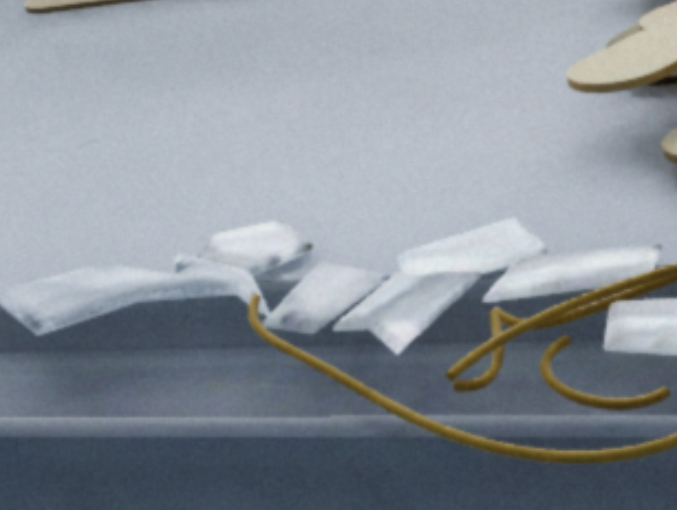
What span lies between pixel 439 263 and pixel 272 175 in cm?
5.4

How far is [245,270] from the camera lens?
0.203 m

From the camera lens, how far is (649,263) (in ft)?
0.598

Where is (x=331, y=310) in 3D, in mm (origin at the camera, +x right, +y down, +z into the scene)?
(-1, 7, 188)

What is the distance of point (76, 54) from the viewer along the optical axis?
0.325 m

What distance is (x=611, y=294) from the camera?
178 millimetres

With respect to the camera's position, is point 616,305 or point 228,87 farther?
point 228,87

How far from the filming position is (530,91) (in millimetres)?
251

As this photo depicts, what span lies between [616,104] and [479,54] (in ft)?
0.140

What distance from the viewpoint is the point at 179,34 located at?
324mm

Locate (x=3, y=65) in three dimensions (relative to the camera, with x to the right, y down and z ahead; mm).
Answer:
(-78, -44, 328)

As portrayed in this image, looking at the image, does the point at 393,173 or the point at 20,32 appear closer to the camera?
the point at 393,173

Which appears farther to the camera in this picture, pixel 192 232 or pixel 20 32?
pixel 20 32

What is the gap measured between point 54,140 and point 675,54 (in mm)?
123

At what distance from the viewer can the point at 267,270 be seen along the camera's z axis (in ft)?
0.680

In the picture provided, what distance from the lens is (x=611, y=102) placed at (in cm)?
23.9

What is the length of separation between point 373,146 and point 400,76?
33mm
